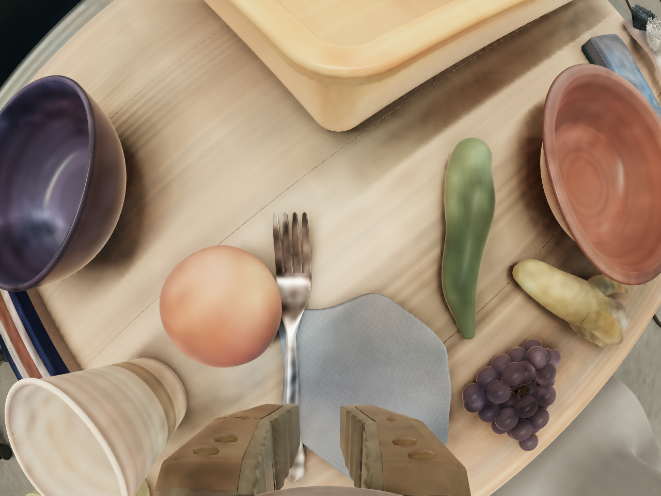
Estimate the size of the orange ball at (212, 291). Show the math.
Physical span ≈ 6.5 cm
Opposite edges: (193, 252), (248, 362)
Apparent span = √((248 - 193)² + (362 - 252)²) = 123 px
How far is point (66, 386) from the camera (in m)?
0.115
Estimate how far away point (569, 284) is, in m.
0.192
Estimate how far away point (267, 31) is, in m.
0.094
